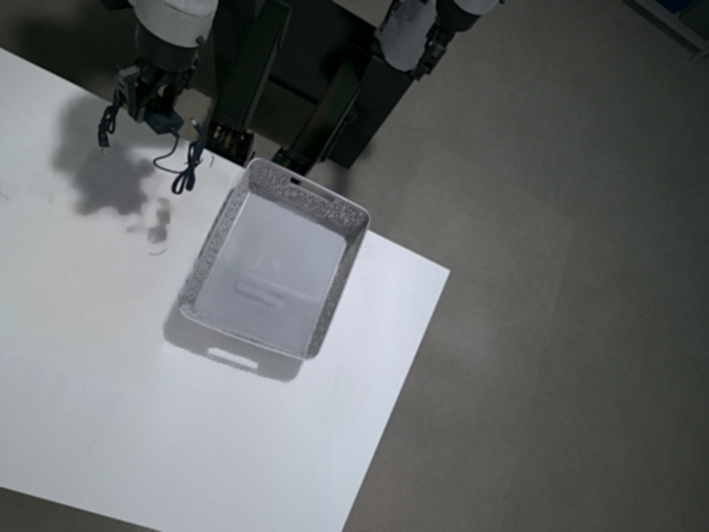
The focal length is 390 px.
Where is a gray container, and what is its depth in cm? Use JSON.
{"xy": [275, 247], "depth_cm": 91.7}
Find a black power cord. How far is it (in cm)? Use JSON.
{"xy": [156, 108], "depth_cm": 61.1}
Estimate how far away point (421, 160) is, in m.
1.96
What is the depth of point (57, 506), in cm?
133.3
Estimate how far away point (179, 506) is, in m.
0.79
